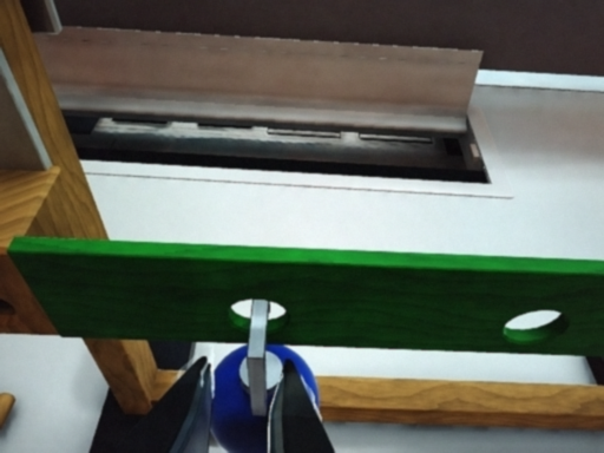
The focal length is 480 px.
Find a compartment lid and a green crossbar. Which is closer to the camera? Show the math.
Compartment lid: pixel (158, 90), depth ≈ 40.7 cm
Green crossbar: pixel (419, 312), depth ≈ 10.2 cm
Depths: 10.2 < 40.7
Closer: green crossbar
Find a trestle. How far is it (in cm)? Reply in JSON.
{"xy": [398, 402], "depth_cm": 20.7}
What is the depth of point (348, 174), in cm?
35.5
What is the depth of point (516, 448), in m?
0.220
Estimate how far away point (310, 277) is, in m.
0.094
